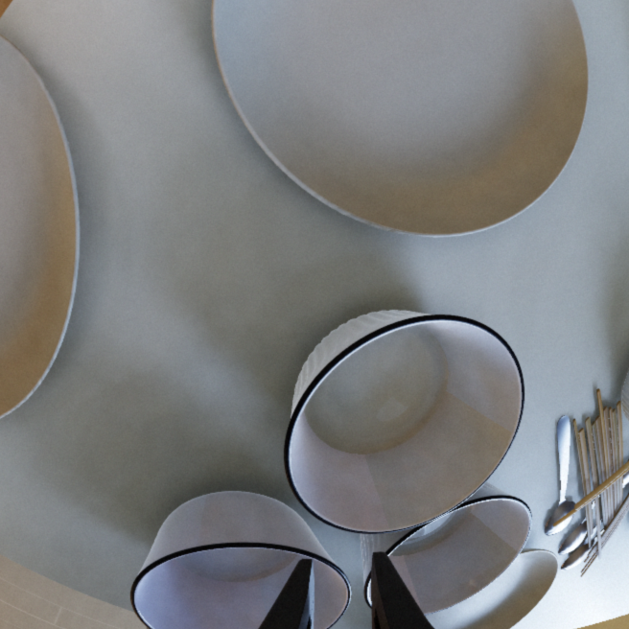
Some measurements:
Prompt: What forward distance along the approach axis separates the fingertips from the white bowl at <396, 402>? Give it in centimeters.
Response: Approx. 13 cm.

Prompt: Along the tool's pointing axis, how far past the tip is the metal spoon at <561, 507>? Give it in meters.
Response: Something like 0.18 m.

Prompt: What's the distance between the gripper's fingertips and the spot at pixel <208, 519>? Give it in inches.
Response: About 4 in straight-line.

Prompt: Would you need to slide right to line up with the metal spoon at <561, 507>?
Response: yep

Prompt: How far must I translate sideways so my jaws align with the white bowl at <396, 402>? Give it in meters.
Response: That's 0.03 m to the right.

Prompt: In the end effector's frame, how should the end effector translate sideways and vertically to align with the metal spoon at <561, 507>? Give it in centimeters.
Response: Move the gripper 20 cm to the right and 17 cm down.

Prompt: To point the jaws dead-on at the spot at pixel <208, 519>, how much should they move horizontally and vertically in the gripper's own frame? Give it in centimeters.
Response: The sideways and vertical offset from the gripper's axis to the spot at pixel <208, 519> is 6 cm to the left and 6 cm down.

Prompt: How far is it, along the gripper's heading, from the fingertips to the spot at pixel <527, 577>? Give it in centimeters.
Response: I'd say 17 cm.

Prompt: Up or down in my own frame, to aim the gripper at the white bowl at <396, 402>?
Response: Shift down.

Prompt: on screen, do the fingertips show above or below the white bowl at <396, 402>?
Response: In the photo, the fingertips are below the white bowl at <396, 402>.

